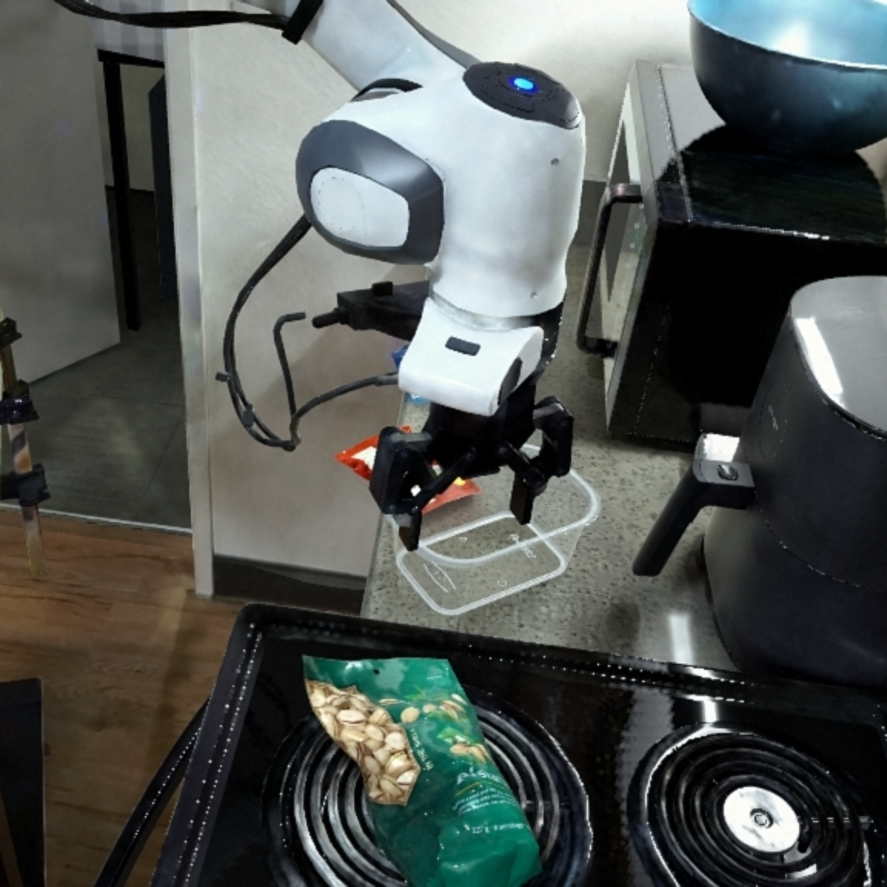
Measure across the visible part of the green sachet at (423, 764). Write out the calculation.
True span ≈ 9.3 cm
Opposite edges: (366, 793), (483, 736)
Span in pixels = √((483 − 366)² + (793 − 736)²) = 130 px
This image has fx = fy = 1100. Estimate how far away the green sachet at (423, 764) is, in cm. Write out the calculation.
Depth = focal length × true span ÷ span in pixels = 1100 × 9.3 ÷ 130 = 78.7 cm
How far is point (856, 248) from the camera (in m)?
1.043
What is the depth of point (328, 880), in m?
0.719
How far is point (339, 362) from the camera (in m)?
1.811
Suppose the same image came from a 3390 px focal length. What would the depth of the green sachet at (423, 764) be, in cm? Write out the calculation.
Depth = focal length × true span ÷ span in pixels = 3390 × 9.3 ÷ 130 = 242.5 cm
